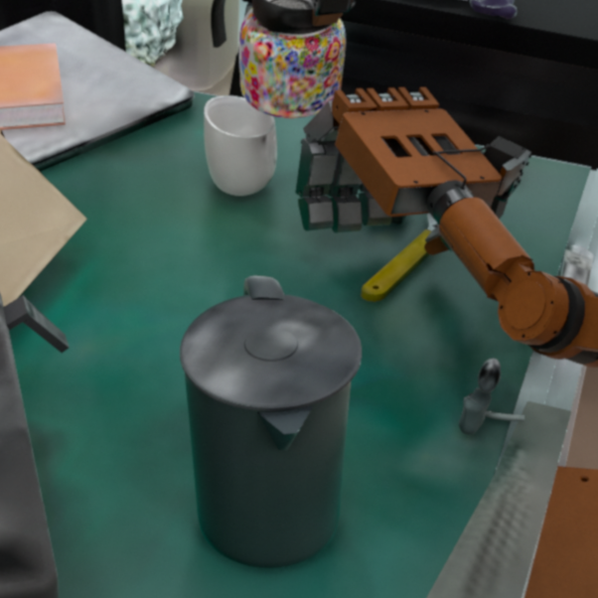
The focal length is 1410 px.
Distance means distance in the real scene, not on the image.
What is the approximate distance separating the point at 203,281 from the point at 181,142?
0.291 meters

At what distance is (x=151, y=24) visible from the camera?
2572mm

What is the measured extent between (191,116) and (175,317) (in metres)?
0.417

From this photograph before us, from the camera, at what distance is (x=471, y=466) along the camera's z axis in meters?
1.255

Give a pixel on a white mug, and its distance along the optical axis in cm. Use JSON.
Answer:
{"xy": [244, 159], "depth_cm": 155.4}

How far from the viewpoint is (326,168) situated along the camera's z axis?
1.460 meters

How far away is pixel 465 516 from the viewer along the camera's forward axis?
120.4cm

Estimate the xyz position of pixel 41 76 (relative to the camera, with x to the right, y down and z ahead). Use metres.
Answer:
(-0.313, -0.270, 1.714)

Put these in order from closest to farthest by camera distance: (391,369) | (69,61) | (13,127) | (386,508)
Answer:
1. (386,508)
2. (391,369)
3. (13,127)
4. (69,61)

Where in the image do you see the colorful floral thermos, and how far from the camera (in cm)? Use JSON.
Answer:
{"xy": [286, 89], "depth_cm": 148.3}

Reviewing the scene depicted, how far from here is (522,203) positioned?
1.620m

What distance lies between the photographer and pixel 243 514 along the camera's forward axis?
3.624ft

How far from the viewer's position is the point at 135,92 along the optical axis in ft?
5.767

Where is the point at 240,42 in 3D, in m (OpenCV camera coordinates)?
(-0.061, -0.271, 1.491)

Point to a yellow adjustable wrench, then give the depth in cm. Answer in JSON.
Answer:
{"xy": [398, 274], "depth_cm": 147.6}

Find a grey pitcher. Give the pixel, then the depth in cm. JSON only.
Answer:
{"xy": [272, 456], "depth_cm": 106.3}

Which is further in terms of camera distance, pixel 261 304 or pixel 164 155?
pixel 164 155

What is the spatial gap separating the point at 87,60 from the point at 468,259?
76.4 centimetres

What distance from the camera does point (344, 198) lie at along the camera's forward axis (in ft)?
4.919

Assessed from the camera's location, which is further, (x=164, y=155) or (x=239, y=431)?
(x=164, y=155)

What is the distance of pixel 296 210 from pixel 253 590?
570mm
